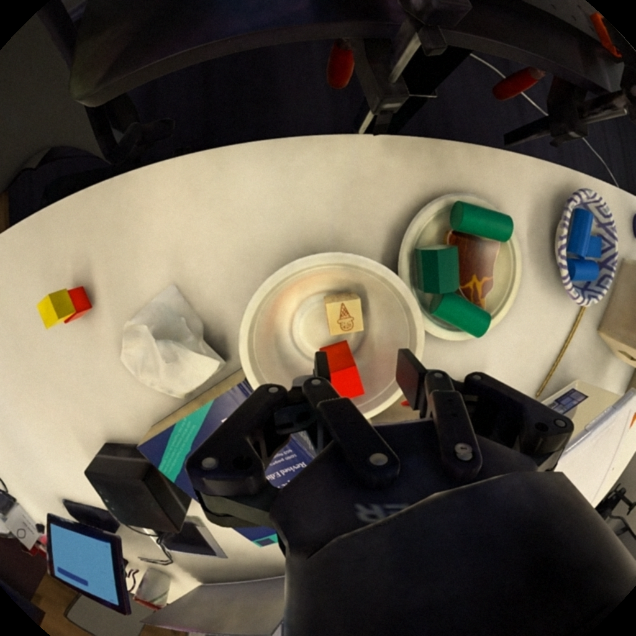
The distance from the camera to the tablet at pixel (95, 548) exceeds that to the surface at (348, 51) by 13.5 centimetres.
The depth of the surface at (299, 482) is 6.9 centimetres.
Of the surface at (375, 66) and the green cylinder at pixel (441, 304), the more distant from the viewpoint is the green cylinder at pixel (441, 304).
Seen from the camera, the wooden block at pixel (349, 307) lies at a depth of 24.2 centimetres.
